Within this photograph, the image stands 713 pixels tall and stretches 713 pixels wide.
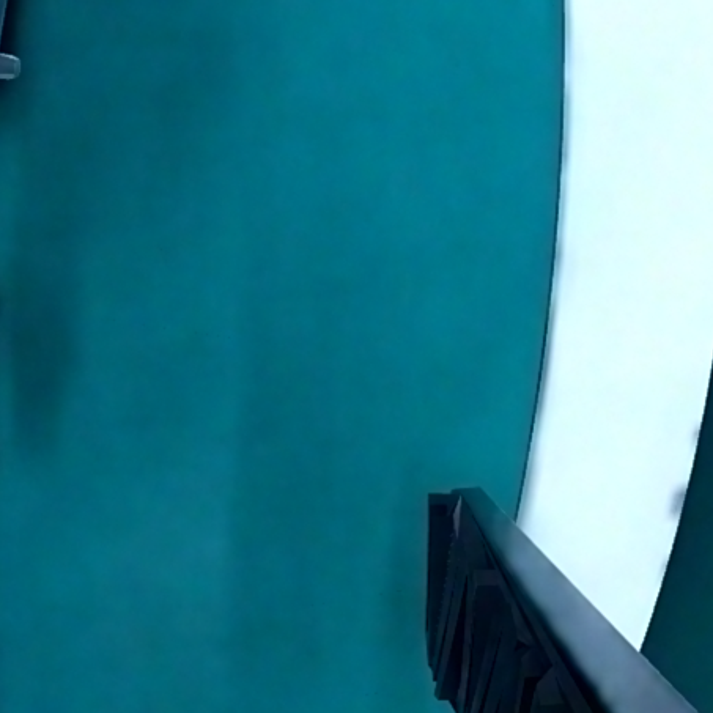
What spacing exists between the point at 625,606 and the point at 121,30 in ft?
0.473

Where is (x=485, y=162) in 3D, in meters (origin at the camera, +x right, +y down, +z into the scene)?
(0.022, -0.031, 0.111)

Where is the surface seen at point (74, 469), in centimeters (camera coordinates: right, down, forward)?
(-4.7, 2.1, 11.3)

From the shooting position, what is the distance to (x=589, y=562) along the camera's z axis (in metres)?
0.131

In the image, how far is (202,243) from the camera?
0.107m

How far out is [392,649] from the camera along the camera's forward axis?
130 millimetres

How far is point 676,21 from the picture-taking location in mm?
109

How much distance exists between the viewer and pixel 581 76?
10.9cm

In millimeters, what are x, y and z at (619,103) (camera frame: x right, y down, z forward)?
(47, -41, 111)

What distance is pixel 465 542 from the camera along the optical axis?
0.232ft

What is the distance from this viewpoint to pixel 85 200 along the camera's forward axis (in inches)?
4.05

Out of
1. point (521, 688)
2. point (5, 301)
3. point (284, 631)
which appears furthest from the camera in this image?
point (284, 631)

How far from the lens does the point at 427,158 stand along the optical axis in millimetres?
109

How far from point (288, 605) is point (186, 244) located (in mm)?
67

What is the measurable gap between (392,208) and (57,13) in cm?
6.3

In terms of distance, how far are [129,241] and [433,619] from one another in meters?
0.071

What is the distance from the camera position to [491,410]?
12.1 cm

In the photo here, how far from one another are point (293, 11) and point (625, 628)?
136mm

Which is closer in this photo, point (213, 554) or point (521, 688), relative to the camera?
point (521, 688)

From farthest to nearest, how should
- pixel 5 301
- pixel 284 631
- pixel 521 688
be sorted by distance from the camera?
1. pixel 284 631
2. pixel 5 301
3. pixel 521 688

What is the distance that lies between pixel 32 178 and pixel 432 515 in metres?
0.078
